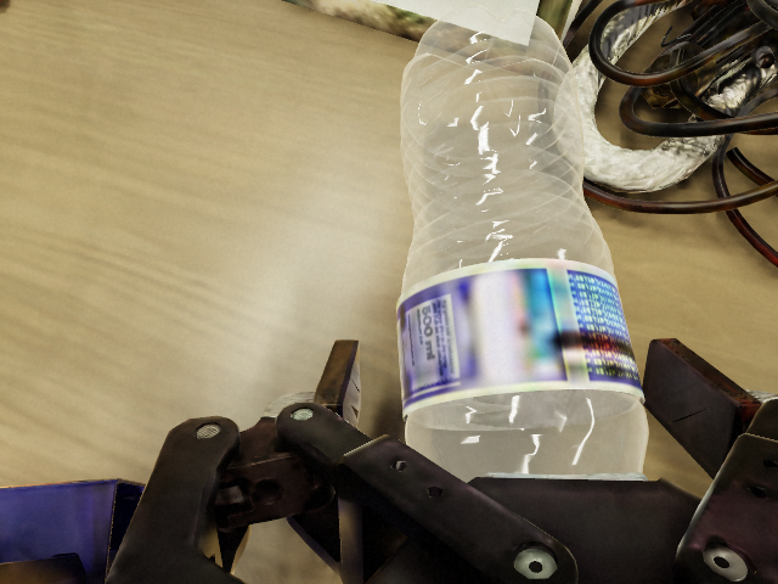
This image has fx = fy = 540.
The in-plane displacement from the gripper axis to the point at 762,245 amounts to 10.4 cm to the right and 2.4 cm up.
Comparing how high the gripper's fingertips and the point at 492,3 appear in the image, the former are lower.
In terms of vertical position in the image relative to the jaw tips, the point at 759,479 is further down.
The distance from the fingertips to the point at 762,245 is 11.3 cm.
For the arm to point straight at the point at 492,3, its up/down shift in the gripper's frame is 11.4 cm up.
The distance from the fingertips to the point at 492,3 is 16.5 cm.
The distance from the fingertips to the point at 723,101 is 14.6 cm.
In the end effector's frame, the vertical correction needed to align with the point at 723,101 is 7.3 cm up.
